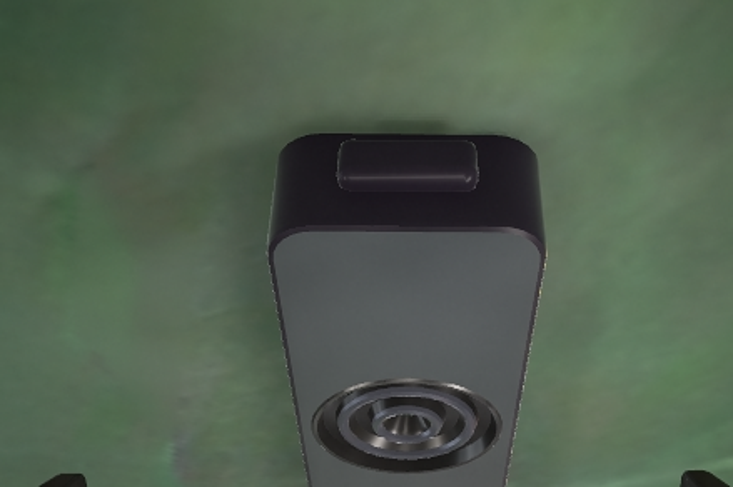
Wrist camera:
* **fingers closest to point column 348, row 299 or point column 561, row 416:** Point column 348, row 299.
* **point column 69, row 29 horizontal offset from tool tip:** Left 4.7 centimeters.
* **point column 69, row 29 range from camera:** 13.9 centimeters.
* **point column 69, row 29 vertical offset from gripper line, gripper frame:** Up 4.8 centimeters.
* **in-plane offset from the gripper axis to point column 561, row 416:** Right 3.9 centimeters, then down 5.8 centimeters.
